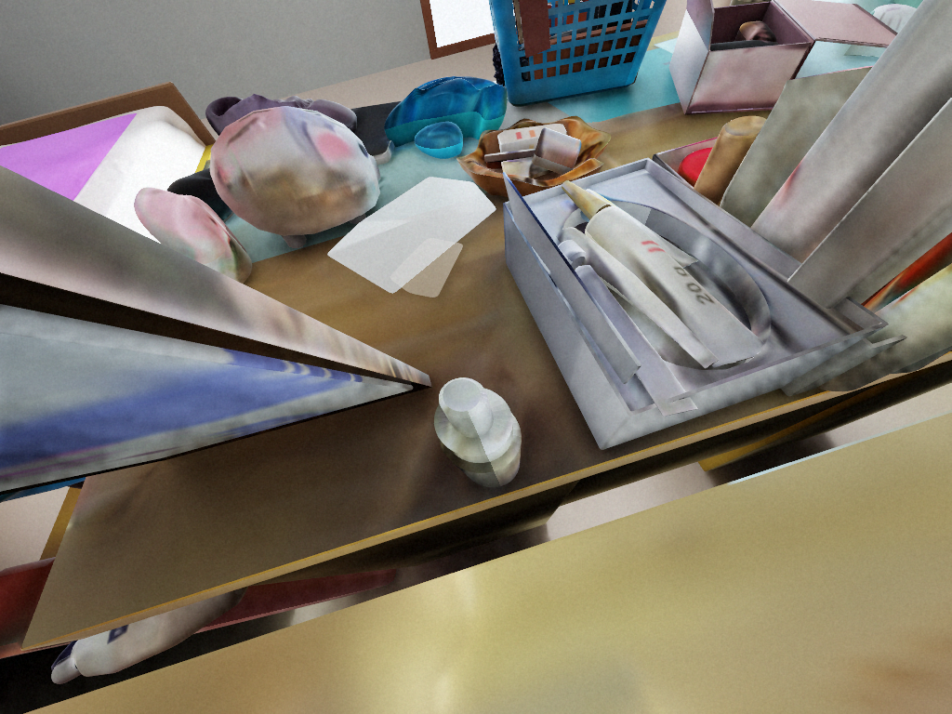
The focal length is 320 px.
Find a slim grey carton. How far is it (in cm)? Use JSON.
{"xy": [918, 198], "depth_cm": 12.6}
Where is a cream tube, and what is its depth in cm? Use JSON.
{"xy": [610, 271], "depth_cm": 19.4}
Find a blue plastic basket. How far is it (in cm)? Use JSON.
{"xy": [602, 80], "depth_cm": 43.6}
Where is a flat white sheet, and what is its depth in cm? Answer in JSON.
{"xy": [414, 239], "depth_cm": 32.7}
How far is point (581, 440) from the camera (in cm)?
20.9
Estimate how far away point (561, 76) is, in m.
0.43
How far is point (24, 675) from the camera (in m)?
0.80
